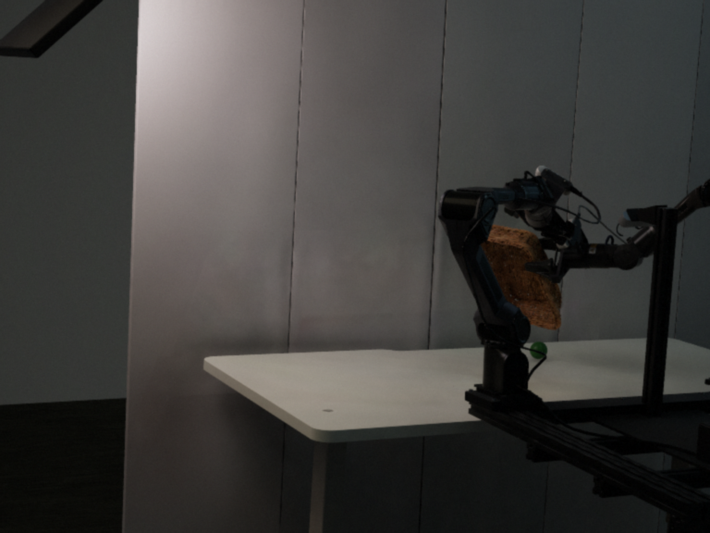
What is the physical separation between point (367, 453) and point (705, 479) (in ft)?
4.118

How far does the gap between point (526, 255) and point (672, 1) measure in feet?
3.162

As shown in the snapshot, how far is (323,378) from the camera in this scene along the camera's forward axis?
3.129 metres

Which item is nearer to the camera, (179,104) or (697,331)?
(179,104)

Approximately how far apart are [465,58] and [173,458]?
1.240 metres

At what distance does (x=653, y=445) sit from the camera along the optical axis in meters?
2.580

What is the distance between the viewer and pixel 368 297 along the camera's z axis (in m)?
3.483

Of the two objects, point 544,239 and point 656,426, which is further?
point 544,239

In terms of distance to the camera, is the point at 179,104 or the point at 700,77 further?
the point at 700,77

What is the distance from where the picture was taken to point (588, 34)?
11.985 feet

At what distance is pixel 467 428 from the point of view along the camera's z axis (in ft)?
9.218

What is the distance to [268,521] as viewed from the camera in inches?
136.04

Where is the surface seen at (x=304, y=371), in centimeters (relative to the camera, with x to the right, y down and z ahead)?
(-11.7, 24.3, 318.6)

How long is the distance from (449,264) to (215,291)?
0.644m

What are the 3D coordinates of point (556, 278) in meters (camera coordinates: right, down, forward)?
(0.457, 0.026, 3.126)

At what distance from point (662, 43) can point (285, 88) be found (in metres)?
1.126

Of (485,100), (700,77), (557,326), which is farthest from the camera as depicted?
(700,77)

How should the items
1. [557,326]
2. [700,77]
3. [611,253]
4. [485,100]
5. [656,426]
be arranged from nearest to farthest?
[656,426] < [611,253] < [557,326] < [485,100] < [700,77]

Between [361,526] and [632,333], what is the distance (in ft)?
3.128

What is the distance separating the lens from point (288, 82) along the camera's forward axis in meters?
3.303

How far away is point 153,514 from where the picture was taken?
3.318 meters

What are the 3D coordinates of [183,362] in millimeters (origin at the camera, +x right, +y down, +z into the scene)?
(-411, 229, 3293)

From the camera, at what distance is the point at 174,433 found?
331.0cm
